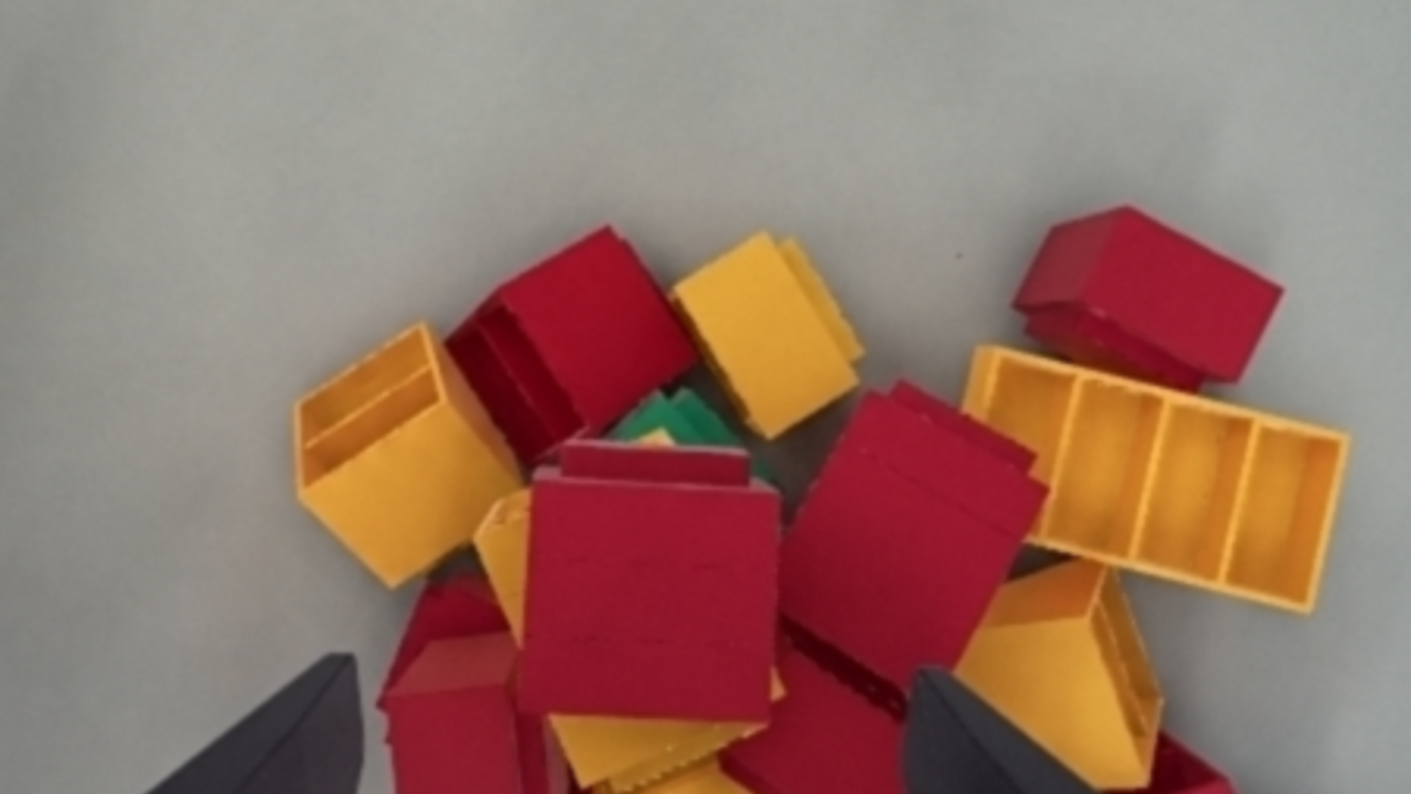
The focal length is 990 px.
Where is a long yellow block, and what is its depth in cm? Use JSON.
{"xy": [1124, 469], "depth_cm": 18.1}
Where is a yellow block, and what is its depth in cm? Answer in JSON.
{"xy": [424, 459], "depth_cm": 18.1}
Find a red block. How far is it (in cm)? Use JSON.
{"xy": [675, 585], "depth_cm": 12.5}
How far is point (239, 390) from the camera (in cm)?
20.6
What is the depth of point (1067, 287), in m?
0.182
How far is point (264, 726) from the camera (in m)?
0.085
